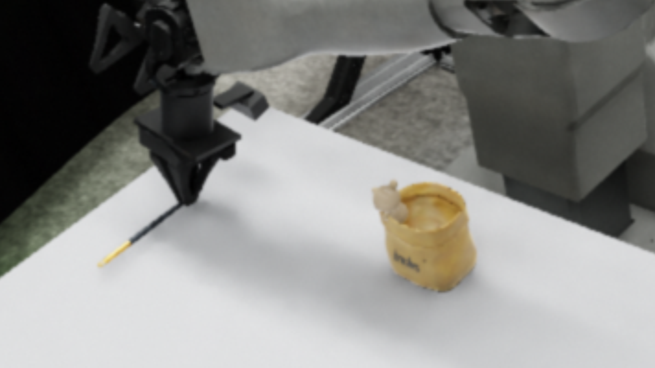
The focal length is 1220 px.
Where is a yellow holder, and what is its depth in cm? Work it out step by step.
Position in the image: (425, 254)
Endpoints: (414, 184), (443, 292)
Apparent span = sqrt((443 - 414)^2 + (292 - 184)^2) = 112 px
True span ≈ 10.8 cm
Depth = focal length * true span / apparent span = 1220 * 10.8 / 112 = 117.6 cm
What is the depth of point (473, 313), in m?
1.118
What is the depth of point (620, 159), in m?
1.563
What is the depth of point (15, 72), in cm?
235.5
